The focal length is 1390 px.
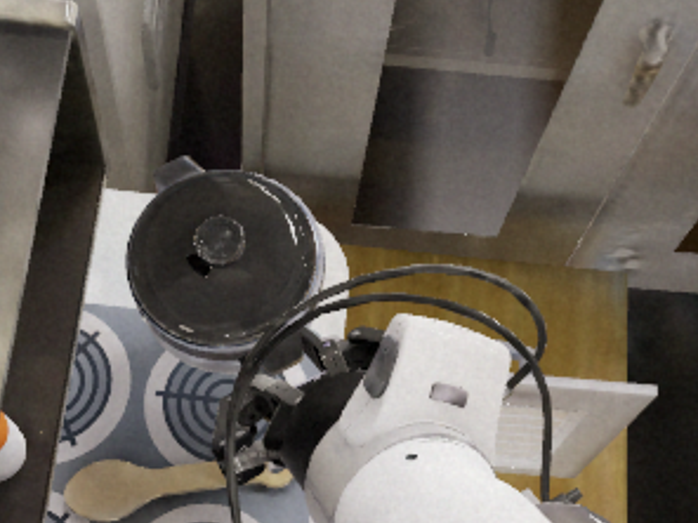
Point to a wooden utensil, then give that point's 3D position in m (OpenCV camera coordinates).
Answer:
(88, 498), at (-0.179, 0.162, 0.961)

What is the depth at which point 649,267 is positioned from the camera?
1.894 m

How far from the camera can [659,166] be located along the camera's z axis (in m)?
1.607

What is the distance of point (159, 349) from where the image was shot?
100.9 cm

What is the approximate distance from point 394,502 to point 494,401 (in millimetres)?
94

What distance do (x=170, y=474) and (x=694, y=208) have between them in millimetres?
947

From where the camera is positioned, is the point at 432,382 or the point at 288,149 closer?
the point at 432,382

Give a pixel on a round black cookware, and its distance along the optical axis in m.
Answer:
[236,232], 0.852 m

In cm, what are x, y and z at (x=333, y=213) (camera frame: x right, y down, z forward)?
(-2.0, -6.2, 178.9)

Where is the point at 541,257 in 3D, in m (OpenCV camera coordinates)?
(0.261, -0.005, 1.886)

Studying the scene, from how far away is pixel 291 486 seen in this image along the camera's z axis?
3.214 feet

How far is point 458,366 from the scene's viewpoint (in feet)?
2.226

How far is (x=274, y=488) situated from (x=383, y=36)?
1.838 feet

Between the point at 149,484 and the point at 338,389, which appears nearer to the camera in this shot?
the point at 338,389

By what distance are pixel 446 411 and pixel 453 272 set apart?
0.075 m

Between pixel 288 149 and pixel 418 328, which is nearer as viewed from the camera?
pixel 418 328

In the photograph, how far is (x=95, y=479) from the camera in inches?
37.99

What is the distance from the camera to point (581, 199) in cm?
170.4

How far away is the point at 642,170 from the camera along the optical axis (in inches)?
63.81
